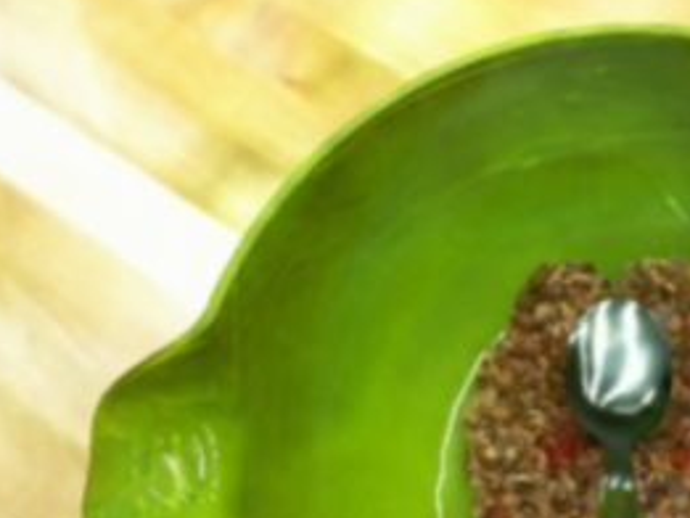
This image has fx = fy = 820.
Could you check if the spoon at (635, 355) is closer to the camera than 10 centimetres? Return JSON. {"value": false}
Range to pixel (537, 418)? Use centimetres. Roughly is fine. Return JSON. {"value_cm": 23}
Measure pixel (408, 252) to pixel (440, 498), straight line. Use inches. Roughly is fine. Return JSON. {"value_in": 3}
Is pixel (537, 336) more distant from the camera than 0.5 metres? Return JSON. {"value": false}
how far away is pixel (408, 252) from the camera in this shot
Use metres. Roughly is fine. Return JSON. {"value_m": 0.23}
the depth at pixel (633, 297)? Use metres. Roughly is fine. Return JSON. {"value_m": 0.24}
